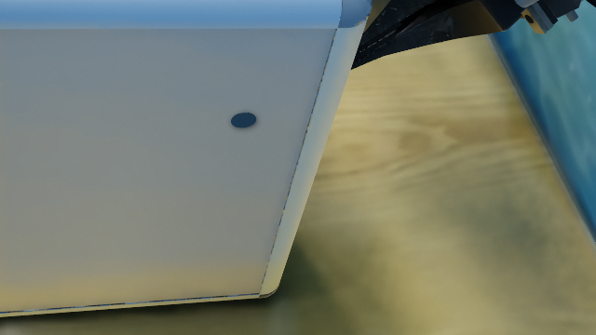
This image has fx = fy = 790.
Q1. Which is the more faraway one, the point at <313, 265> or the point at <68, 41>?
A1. The point at <313, 265>.

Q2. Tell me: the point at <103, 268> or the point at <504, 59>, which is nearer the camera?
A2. The point at <103, 268>.

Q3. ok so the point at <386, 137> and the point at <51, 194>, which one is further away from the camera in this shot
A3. The point at <386, 137>.

